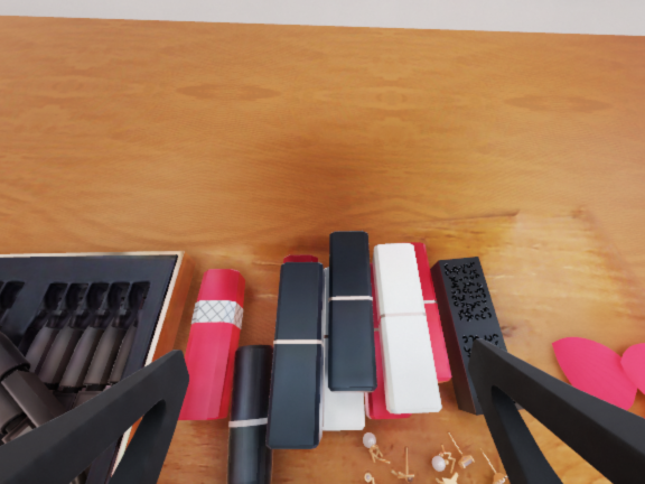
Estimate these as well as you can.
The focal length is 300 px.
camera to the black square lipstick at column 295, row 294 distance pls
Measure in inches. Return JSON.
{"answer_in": 5.4}
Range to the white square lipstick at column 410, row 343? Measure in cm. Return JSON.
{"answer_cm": 12.7}
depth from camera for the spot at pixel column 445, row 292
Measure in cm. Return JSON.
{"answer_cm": 15.3}
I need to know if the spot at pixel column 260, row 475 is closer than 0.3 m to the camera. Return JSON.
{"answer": true}
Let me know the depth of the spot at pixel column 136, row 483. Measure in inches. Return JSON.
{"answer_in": 3.2}
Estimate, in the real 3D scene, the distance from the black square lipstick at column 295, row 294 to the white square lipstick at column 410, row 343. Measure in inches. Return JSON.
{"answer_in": 2.2}
